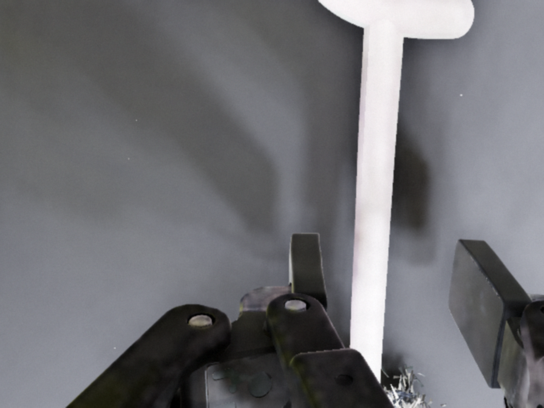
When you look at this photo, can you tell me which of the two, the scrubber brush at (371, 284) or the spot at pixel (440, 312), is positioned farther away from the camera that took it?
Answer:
The spot at pixel (440, 312)
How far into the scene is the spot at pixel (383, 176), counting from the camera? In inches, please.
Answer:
6.0 in
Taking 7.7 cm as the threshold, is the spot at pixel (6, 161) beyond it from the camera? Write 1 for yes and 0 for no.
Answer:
1
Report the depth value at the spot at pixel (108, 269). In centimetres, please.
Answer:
18.3 cm
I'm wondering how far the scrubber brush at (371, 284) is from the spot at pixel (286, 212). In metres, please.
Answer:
0.033 m
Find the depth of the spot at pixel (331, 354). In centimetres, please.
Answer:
9.9 cm
